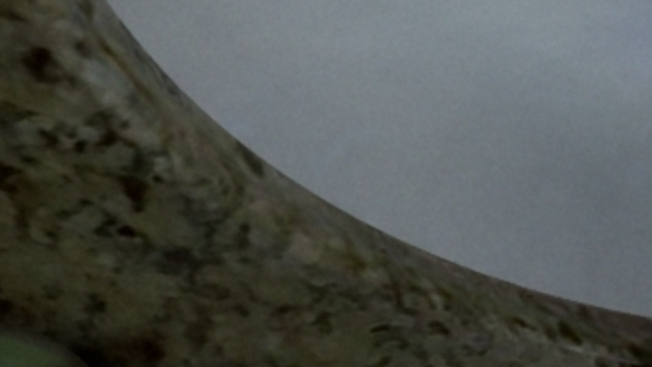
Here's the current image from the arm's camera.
### Of the two, the surface at <449, 113> and the surface at <113, 171>, which one is farther back?
the surface at <449, 113>

### Estimate the distance from the camera to the surface at <592, 167>. No need to be exact. Spell it out.
forty-two centimetres

### How far off is the surface at <156, 0> from whoever took this picture? No need to be exact. Spell it out.
thirty-three centimetres

### camera to the surface at <569, 235> distance pls
No need to be exact. Spell it out.
thirty-nine centimetres

### 89 centimetres — is the surface at <375, 18> closer than that to the camera? True or false?
true

